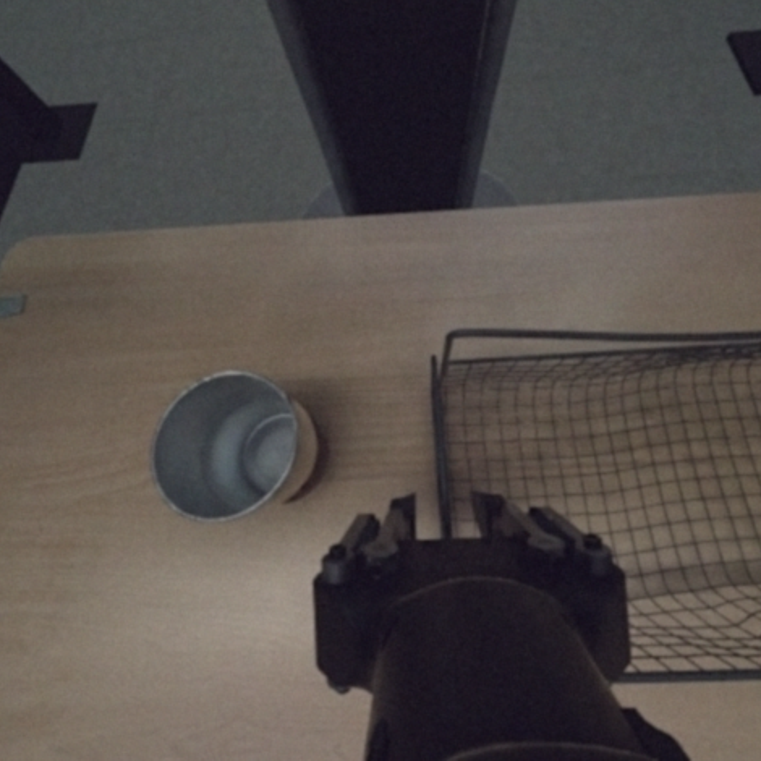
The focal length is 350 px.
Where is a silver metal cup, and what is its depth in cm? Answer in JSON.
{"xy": [229, 471], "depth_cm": 23.9}
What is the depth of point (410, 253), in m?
0.310
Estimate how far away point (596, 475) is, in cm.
24.6
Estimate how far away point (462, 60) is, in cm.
32.6
